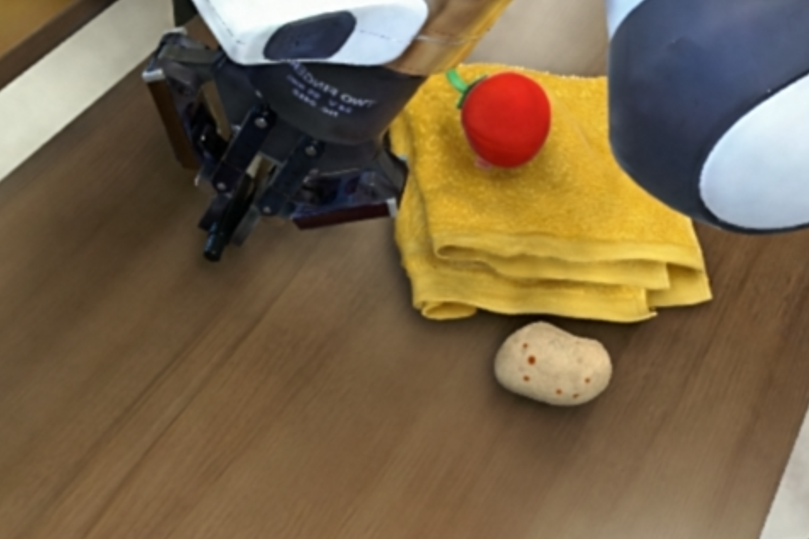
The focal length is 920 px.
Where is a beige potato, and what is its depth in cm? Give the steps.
Pixel: (580, 364)
Edges: (501, 348), (608, 383)
Size in the image = sqrt((608 - 501)^2 + (383 - 348)^2) = 113 px
Actual size: about 5.9 cm
Depth = focal length * actual size / size in the image = 920 * 5.9 / 113 = 48.0 cm
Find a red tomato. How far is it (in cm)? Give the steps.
Pixel: (519, 126)
Edges: (493, 74), (521, 165)
Size in the image = sqrt((521 - 493)^2 + (165 - 74)^2) = 95 px
Actual size: about 5.1 cm
Depth = focal length * actual size / size in the image = 920 * 5.1 / 95 = 49.4 cm
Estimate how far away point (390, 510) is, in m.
0.45
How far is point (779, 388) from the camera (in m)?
0.53
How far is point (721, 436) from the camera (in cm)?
50.7
